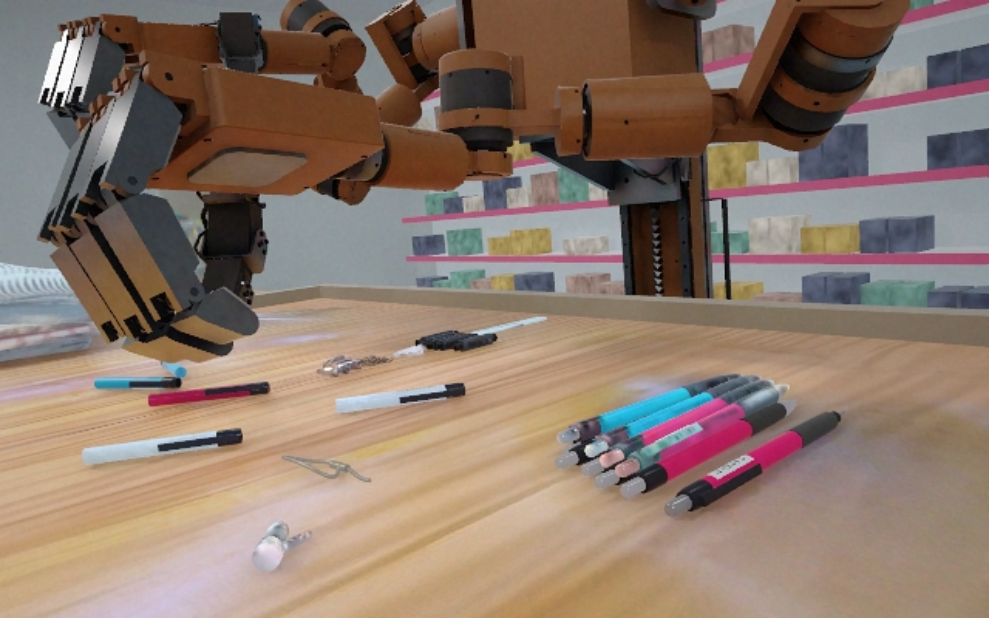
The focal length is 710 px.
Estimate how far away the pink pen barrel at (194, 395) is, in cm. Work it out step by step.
True size ≈ 8.6 cm
Edges: (148, 400), (270, 387)
Size in the image = √((270 − 148)² + (400 − 387)²) = 123 px
Depth = focal length × true size ÷ size in the image = 710 × 8.6 ÷ 123 = 49.6 cm
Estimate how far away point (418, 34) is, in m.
1.279
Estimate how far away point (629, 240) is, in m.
1.275
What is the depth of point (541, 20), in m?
1.025
